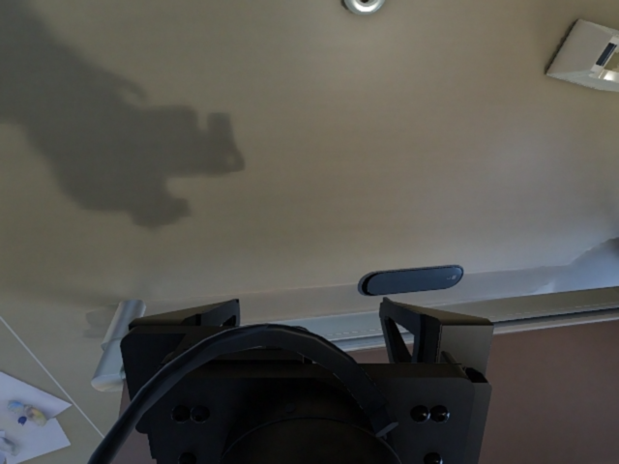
When the black cable grommet cover seen at (398, 277) and the white tape dispenser seen at (583, 44) are compared by camera distance, the farther is the black cable grommet cover.
The estimated depth of the point at (539, 219) from the camera is 54.4 centimeters.
The depth of the point at (261, 72) is 34.1 centimeters.
Comparing the point at (552, 93) with the point at (173, 115), the nearer to the camera is the point at (173, 115).
Seen from the camera, the point at (54, 109) lies at a depth of 33.2 centimeters.
The camera is separated from the point at (427, 211) by 49.4 centimeters.
The point at (344, 211) appears at a camera distance of 46.9 centimeters.
